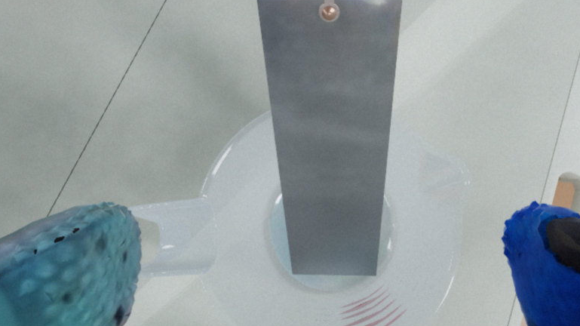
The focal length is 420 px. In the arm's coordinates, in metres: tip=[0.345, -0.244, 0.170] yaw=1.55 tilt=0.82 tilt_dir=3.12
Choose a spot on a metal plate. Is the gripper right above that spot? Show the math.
Metal plate: pixel (336, 82)
Going straight down, the gripper lands at: (329, 212)
Offset right in the image ≈ 0.003 m
Offset up in the image ≈ 0.041 m
Image right, in the arm's axes = (cos(yaw), sin(yaw)) = (cos(1.55), sin(1.55)) = (0.021, 1.000)
Image up, in the arm's axes = (-sin(yaw), cos(yaw)) = (-1.000, 0.021)
Move = offset right * image right + offset up * image up = 0.003 * (0.021, 1.000) + 0.041 * (-1.000, 0.021) = (-0.041, 0.004) m
Goal = tip + move = (0.345, -0.244) + (-0.041, 0.004) = (0.304, -0.240) m
Distance to move = sqrt((-0.041)^2 + 0.004^2) = 0.041 m
Lined up (within 0.02 m)? 0.041 >= 0.02, so no
